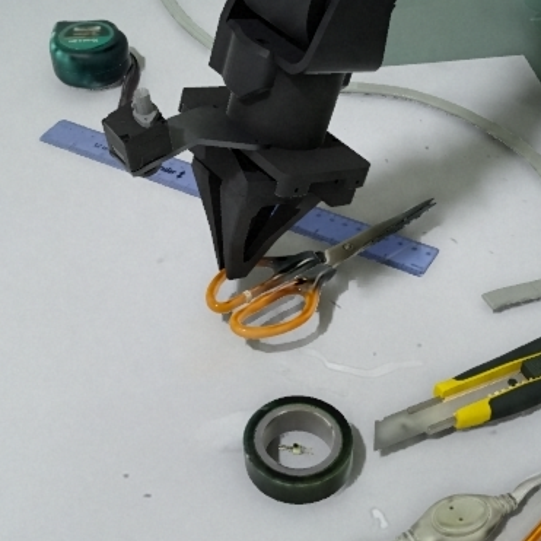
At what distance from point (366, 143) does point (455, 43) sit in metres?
0.174

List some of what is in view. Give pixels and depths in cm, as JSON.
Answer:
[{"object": "white power cord", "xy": [439, 530], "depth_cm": 44.1}]

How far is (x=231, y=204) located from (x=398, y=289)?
0.138 metres

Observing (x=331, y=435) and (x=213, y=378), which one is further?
(x=213, y=378)

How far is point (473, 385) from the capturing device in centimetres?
51.3

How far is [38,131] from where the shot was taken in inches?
28.18

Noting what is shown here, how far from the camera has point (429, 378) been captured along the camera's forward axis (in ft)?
1.751

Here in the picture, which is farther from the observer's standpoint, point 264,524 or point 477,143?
point 477,143

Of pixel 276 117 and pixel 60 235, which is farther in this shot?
pixel 60 235

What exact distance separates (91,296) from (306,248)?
0.145m

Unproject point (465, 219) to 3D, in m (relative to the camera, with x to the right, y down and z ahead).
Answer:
(0.135, -0.035, 0.635)

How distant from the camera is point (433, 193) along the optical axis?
25.84 inches

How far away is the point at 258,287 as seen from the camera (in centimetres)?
55.5

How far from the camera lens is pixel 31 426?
512 mm

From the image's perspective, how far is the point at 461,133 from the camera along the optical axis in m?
0.708

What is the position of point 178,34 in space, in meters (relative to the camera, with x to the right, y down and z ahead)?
(-0.081, -0.207, 0.819)

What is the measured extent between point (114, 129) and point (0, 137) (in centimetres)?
29.4

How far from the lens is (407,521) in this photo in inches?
18.34
